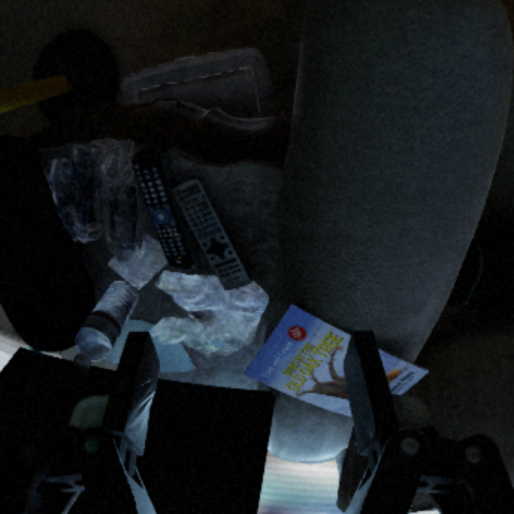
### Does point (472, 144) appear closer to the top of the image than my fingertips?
Yes

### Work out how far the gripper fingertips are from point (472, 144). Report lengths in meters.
0.328m

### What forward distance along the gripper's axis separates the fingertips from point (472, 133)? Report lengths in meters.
0.236m

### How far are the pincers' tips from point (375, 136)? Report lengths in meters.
0.268m

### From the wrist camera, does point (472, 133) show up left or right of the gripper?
Right

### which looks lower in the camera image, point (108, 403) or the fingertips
Point (108, 403)

